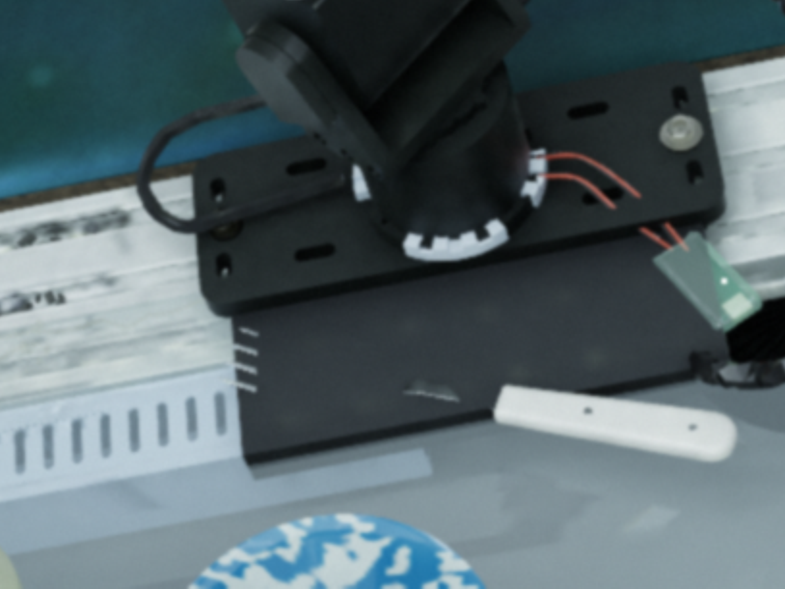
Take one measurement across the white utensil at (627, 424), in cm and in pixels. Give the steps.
True size ≈ 8.8 cm
Opposite edges: (495, 405), (736, 440)
Size in pixels = sqrt((736 - 495)^2 + (440 - 405)^2) = 244 px
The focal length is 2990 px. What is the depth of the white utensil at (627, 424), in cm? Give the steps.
Depth = focal length * true size / size in pixels = 2990 * 8.8 / 244 = 107.8 cm
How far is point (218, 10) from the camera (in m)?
1.224
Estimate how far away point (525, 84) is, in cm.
117.3
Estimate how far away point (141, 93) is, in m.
1.207
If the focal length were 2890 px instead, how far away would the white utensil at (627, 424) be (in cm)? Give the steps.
Depth = focal length * true size / size in pixels = 2890 * 8.8 / 244 = 104.2 cm
